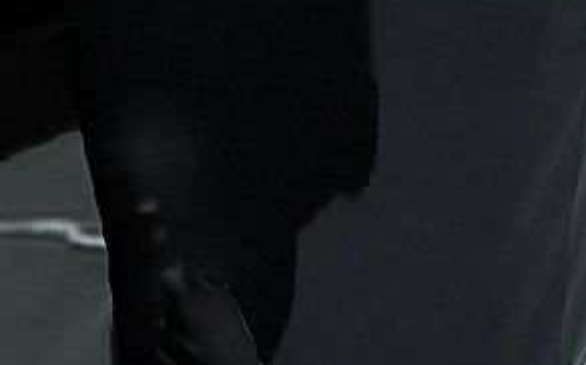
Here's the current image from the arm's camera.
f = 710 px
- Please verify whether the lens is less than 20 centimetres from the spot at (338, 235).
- yes
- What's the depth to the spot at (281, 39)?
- approximately 11.3 centimetres
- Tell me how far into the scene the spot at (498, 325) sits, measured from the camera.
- approximately 17.5 centimetres
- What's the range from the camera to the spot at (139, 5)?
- approximately 9.7 centimetres
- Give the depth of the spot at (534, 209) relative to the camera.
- approximately 17.5 centimetres
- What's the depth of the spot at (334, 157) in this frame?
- approximately 12.4 centimetres
